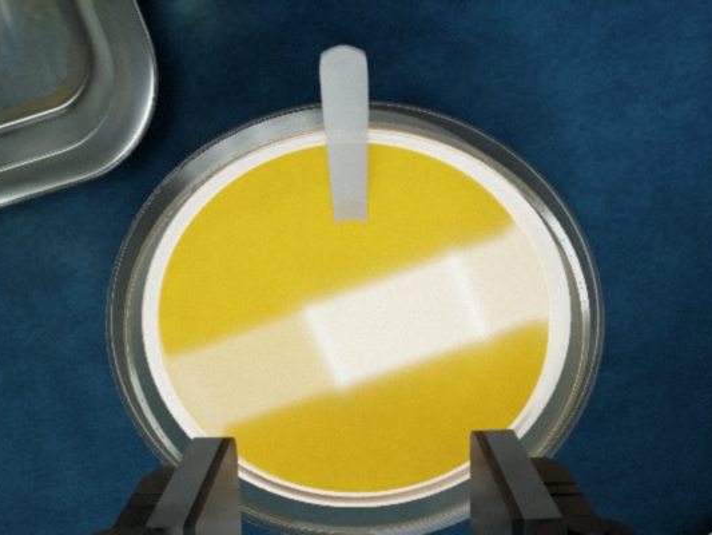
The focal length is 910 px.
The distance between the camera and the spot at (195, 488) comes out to 12.9cm.
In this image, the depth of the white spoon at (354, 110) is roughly 20.7cm.
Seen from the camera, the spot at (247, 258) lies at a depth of 23.7cm.
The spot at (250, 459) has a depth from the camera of 26.3cm.
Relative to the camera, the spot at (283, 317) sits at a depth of 24.4cm.
